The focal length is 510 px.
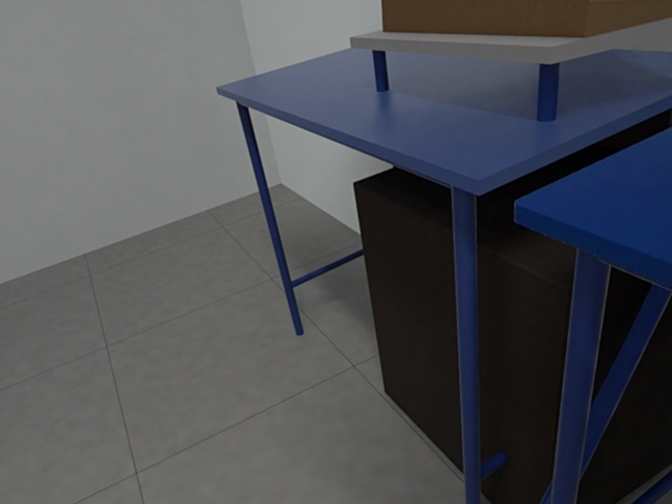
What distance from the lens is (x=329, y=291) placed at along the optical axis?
1713mm

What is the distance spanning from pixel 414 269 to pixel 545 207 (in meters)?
0.47

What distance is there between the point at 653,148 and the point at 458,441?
0.68 meters

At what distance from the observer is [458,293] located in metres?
0.65

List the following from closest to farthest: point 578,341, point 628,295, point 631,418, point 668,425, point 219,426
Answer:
point 578,341, point 628,295, point 631,418, point 668,425, point 219,426

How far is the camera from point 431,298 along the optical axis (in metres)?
0.88

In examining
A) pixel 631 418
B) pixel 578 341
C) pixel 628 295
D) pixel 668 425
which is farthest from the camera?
pixel 668 425

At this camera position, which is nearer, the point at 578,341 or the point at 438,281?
the point at 578,341

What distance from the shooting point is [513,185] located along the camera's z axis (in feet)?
2.84

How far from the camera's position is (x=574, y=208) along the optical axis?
42.7 centimetres

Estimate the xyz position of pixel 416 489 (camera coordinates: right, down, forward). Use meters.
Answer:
(0.164, 0.485, 1.010)

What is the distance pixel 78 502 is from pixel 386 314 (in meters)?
0.82

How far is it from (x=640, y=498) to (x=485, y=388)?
0.26 m

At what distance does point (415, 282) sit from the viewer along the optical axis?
91.7 centimetres

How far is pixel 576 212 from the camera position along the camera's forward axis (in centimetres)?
42.0

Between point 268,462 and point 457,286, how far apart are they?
2.364 ft

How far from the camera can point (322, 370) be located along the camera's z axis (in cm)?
137.4

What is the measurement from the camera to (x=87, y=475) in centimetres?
117.3

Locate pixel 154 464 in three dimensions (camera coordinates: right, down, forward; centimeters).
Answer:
(-43.5, 50.9, 117.4)

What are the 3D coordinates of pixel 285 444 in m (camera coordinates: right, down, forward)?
(-0.118, 0.455, 1.164)

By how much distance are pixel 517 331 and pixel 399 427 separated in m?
0.55

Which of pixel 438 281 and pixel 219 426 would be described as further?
pixel 219 426
